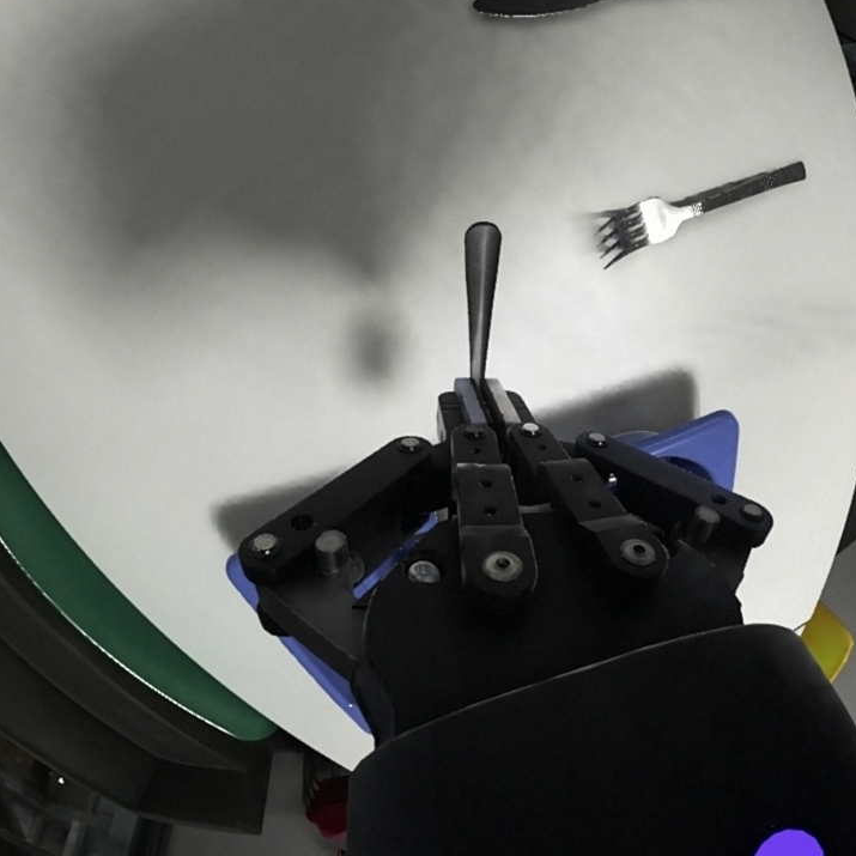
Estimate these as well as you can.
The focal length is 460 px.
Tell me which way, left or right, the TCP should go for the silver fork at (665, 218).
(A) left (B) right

B

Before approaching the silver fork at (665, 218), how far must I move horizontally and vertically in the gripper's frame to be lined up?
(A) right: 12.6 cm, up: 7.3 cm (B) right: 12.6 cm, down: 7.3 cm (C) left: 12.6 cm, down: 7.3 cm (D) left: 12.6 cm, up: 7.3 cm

A

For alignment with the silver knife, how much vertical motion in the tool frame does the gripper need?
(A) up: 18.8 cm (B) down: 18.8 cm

A

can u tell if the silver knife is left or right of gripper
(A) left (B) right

B

